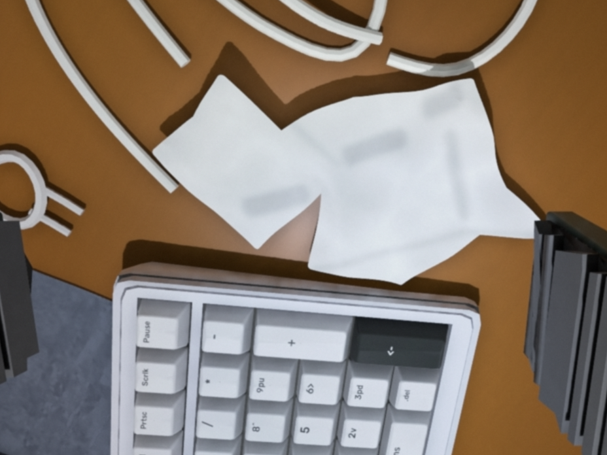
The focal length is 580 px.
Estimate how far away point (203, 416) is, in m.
0.23
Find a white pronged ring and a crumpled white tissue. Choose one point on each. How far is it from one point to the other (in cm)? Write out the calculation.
White pronged ring: pixel (43, 189), depth ≈ 23.1 cm
Crumpled white tissue: pixel (414, 174), depth ≈ 23.0 cm
Difference in the image plane ≈ 14.8 cm
Depth difference = 23.1 − 23.0 = 0.1 cm
Distance = √(difference in the image plane² + depth difference²) = √(14.8² + 0.1²) = 14.8 cm
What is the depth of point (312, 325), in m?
0.22
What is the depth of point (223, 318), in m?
0.22
